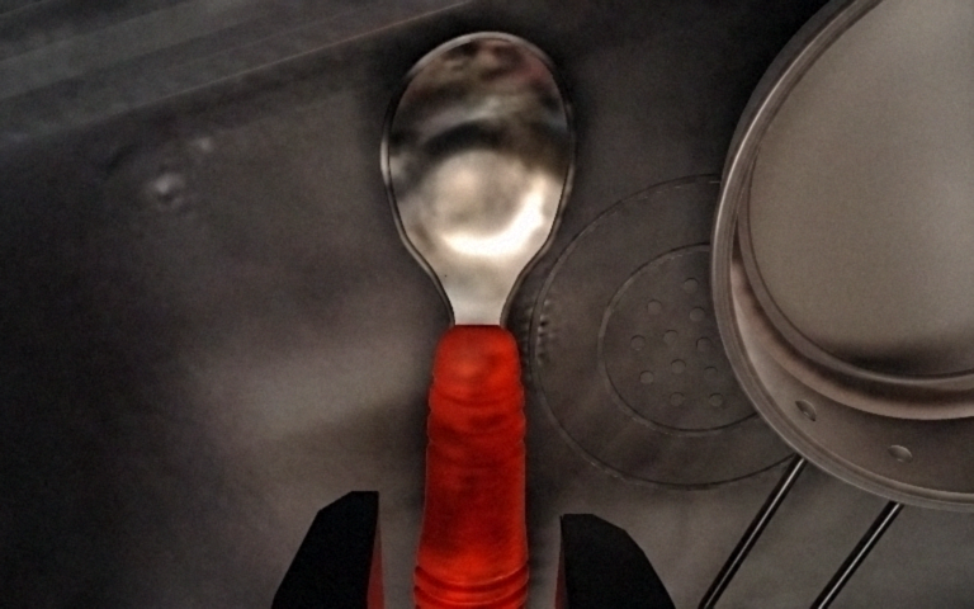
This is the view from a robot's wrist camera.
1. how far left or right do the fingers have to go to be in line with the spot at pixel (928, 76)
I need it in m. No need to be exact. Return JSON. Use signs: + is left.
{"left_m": -0.08}
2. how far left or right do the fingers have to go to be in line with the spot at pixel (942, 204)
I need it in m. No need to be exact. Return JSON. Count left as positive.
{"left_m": -0.08}
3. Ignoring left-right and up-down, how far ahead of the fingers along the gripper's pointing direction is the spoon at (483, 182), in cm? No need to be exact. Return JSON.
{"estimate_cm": 2}
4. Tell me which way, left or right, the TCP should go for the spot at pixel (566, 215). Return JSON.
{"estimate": "right"}
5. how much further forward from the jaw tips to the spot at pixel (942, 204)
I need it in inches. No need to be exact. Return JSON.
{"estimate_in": 1}
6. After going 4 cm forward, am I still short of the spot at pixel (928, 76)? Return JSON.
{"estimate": false}
